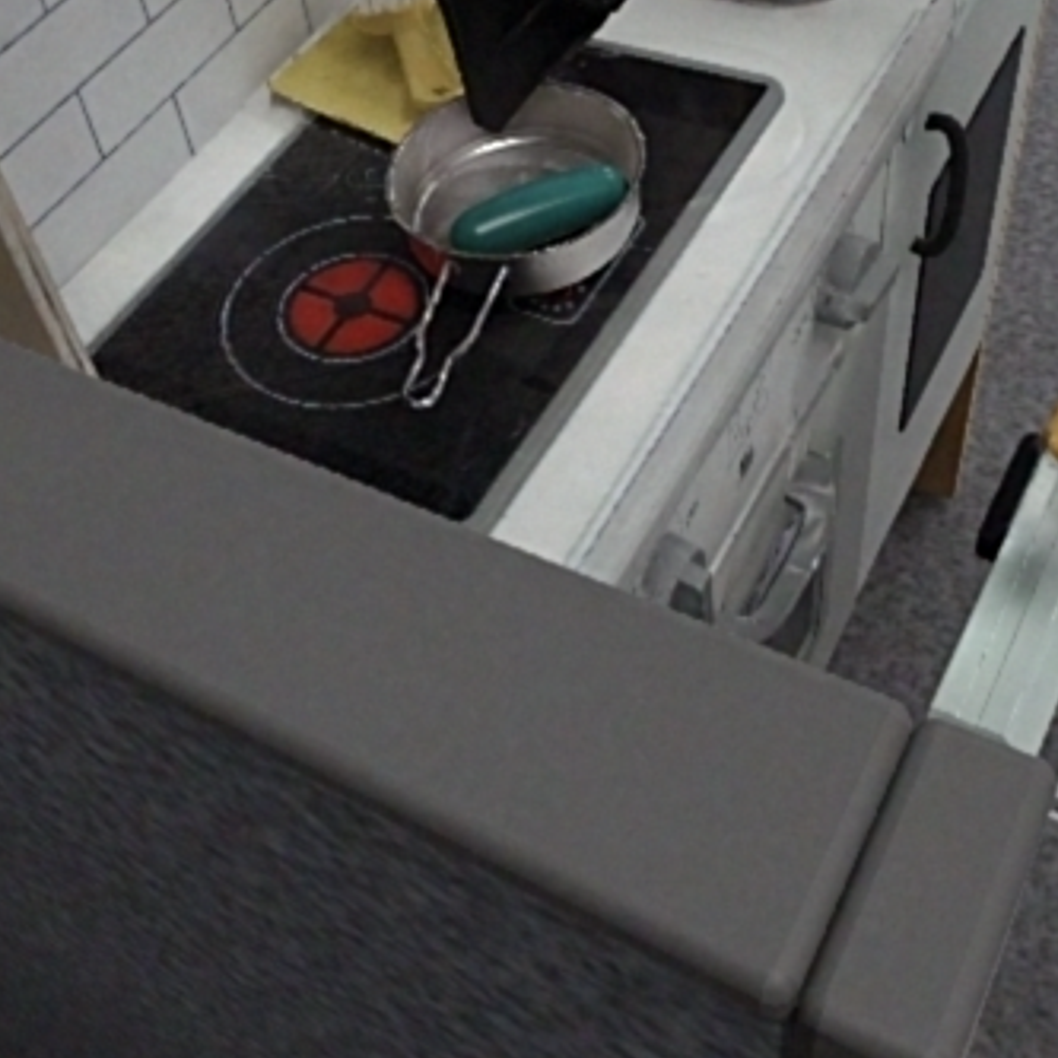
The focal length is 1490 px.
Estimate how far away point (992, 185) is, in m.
0.93
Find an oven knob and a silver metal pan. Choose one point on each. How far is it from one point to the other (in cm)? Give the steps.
Oven knob: at (849, 287), depth ≈ 63.1 cm
Silver metal pan: at (570, 128), depth ≈ 59.9 cm
Difference across the image ≈ 13.7 cm
Depth difference = 63.1 - 59.9 = 3.2 cm
Distance = √(difference across the image² + depth difference²) = √(13.7² + 3.2²) = 14.1 cm
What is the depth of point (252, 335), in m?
0.59
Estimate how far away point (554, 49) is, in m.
0.57
